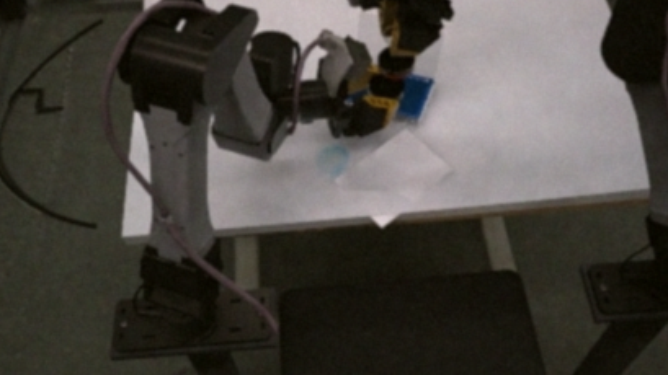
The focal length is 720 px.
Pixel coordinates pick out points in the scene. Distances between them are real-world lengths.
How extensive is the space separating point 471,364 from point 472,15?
1.911 feet

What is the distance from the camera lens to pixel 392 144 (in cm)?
107.4

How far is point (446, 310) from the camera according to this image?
1.114 metres

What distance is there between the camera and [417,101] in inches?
43.39

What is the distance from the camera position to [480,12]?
1.228m

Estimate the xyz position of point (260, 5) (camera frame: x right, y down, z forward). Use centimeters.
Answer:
(-12.8, -31.8, 125.2)

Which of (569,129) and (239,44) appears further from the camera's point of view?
(569,129)

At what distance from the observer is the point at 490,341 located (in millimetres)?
1083

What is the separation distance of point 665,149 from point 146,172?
27.49 inches

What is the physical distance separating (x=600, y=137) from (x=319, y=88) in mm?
431

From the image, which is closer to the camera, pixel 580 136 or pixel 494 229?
pixel 580 136

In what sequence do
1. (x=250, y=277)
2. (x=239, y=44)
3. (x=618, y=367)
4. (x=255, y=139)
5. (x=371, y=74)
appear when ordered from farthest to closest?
(x=250, y=277)
(x=618, y=367)
(x=371, y=74)
(x=255, y=139)
(x=239, y=44)

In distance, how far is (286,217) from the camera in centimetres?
100.9

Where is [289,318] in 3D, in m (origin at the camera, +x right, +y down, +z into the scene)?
(-0.069, 0.205, 1.116)

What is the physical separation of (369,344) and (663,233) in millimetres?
456

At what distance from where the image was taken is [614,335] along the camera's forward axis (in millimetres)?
1068

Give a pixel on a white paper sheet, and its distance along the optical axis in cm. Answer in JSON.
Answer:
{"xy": [402, 158], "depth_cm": 105.9}

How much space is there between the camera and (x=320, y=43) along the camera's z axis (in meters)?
0.932
